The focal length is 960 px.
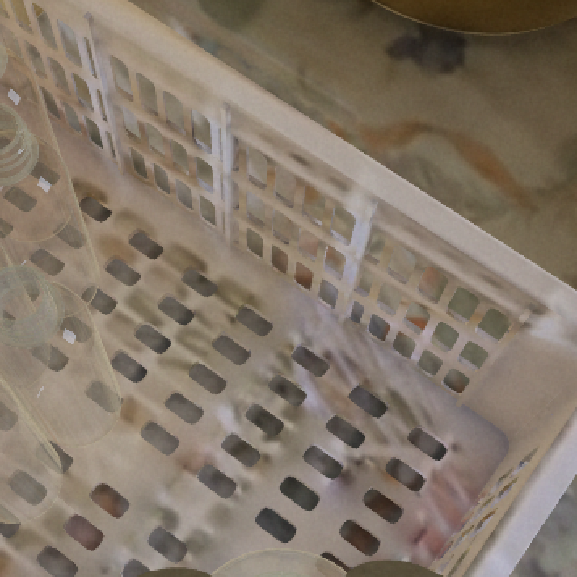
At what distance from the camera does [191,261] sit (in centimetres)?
59.3

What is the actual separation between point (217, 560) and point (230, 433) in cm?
7.4

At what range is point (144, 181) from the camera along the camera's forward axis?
24.02 inches

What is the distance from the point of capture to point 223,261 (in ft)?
1.951

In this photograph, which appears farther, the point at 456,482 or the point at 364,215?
the point at 456,482

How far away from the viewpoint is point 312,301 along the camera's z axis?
1.926 feet

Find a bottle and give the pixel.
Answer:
[33, 327]

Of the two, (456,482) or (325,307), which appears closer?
(456,482)

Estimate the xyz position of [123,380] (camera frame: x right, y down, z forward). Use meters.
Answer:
(-0.098, 0.054, 0.561)

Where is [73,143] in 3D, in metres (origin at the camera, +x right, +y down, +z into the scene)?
(-0.139, -0.093, 0.622)

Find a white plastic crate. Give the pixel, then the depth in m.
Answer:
(535, 372), 0.477 m

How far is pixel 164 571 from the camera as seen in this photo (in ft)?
0.661

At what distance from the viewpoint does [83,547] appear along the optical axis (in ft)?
1.708

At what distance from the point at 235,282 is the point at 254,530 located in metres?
0.153

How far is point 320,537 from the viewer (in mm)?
530

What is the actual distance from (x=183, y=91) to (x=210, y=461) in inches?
8.13

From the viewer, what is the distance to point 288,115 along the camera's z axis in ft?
1.489

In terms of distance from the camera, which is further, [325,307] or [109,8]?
[325,307]

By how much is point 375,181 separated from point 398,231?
0.088 feet
